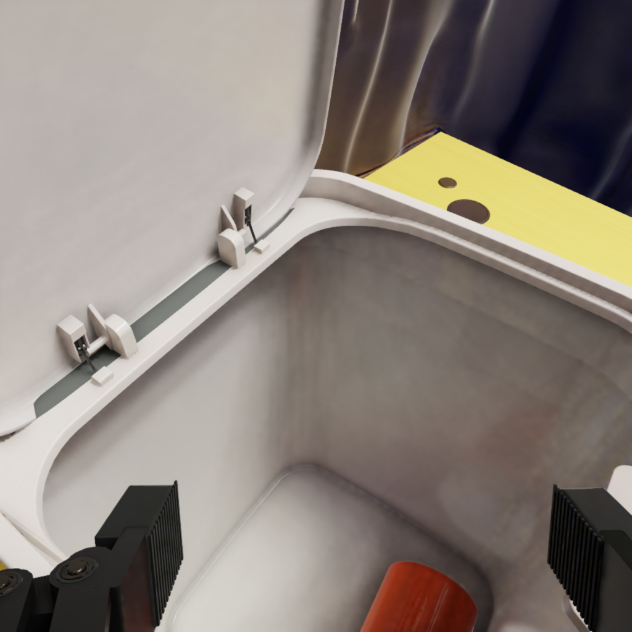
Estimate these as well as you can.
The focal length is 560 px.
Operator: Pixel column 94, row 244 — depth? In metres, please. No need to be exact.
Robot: About 0.19 metres from the camera.
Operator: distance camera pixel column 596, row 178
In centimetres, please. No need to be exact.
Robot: I'd estimate 102 centimetres.
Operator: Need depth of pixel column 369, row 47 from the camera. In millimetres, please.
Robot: 549 millimetres from the camera.
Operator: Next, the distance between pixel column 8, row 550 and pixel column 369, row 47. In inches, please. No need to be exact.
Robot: 21 inches
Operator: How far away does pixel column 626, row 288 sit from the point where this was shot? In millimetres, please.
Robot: Its depth is about 234 millimetres.
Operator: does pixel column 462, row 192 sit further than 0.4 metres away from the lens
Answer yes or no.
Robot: yes
